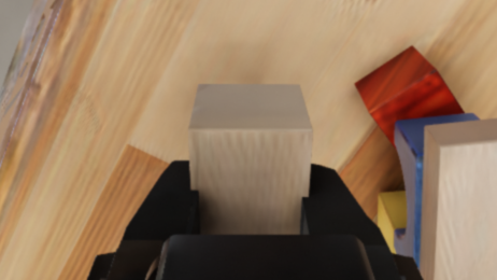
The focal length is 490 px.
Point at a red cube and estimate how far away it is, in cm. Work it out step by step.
Pixel: (402, 89)
Edges: (375, 120), (441, 76)
Size in pixels = sqrt((441 - 375)^2 + (120 - 76)^2) = 79 px
Physical size: about 2.8 cm
Distance = focal length * physical size / size in pixels = 490 * 2.8 / 79 = 17.4 cm
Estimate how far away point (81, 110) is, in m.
0.218
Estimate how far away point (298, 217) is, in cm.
12.2
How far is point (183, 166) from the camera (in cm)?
13.0
